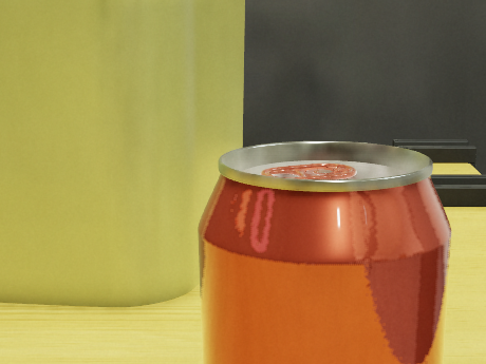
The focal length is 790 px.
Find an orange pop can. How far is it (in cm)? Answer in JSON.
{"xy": [323, 363], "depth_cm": 17.9}
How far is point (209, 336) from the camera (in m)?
0.195
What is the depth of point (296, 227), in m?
0.173
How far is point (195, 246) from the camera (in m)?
0.436
